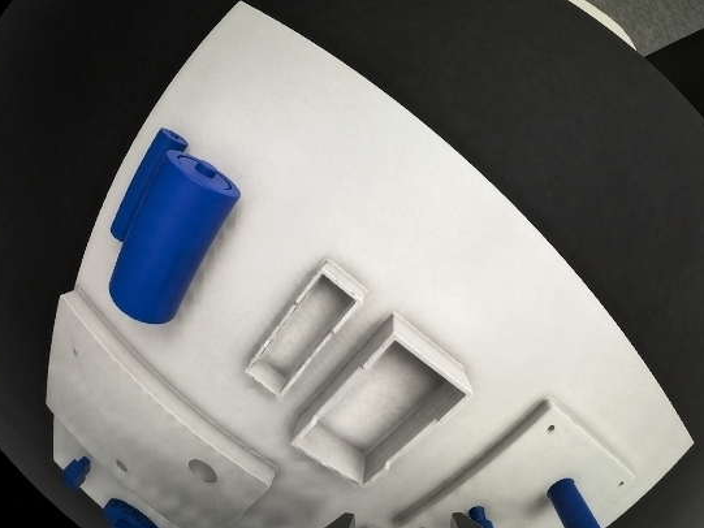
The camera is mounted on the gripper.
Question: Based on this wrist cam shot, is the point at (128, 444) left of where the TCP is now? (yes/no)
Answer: Yes.

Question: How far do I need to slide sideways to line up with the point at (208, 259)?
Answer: Left 3.2 inches.

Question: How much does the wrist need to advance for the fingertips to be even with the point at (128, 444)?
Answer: 0.8 inches.

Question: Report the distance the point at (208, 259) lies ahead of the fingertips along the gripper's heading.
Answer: 0.7 inches.

